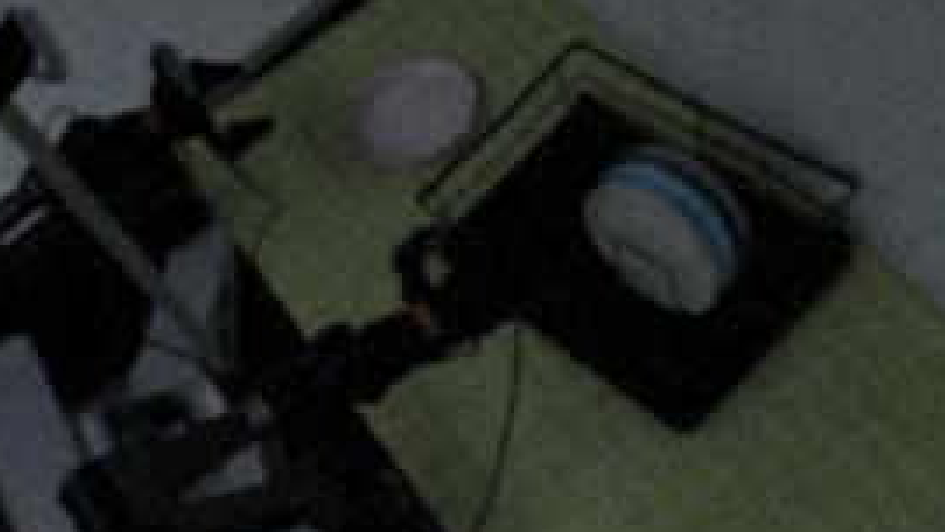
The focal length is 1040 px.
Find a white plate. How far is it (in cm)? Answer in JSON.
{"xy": [642, 232], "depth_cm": 117.9}
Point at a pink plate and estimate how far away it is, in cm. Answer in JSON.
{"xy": [414, 106], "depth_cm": 149.7}
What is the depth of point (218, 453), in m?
0.90
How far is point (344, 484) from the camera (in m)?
1.08
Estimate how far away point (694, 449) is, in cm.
115.8
